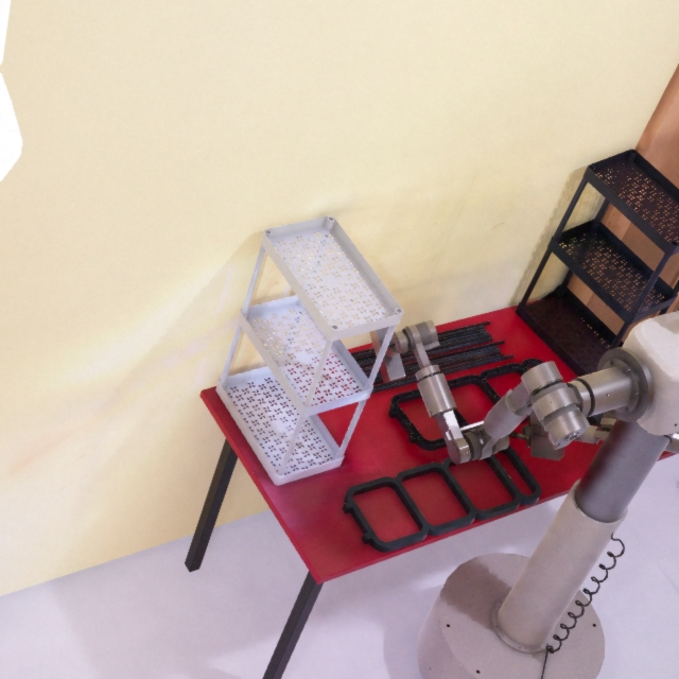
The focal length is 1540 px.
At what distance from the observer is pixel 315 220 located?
3.821 meters

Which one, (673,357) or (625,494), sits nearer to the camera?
(673,357)

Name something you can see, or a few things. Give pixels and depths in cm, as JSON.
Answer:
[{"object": "black tray shelf", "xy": [616, 163], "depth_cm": 437.9}, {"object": "white tray shelf", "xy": [303, 300], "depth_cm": 364.5}]

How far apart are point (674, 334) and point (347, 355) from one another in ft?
2.736

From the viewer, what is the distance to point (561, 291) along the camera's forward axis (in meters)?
4.766

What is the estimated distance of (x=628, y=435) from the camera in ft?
12.464

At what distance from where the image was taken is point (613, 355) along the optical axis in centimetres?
359.5

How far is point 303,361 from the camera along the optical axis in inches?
154.07

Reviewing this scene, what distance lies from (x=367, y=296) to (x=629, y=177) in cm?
103.7

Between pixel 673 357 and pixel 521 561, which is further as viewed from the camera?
pixel 521 561

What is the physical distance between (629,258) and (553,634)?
112.2 centimetres

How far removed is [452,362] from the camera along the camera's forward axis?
4444 mm

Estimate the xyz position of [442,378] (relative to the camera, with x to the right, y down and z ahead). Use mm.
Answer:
(257, 96, 3836)

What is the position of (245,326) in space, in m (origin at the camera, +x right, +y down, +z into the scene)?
(-0.239, -0.034, 3.922)

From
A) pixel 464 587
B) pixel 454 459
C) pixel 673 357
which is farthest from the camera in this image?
pixel 464 587

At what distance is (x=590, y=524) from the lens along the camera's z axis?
4.009m

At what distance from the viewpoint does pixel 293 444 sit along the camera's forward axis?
3.865 meters

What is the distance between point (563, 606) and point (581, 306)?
97.1 centimetres
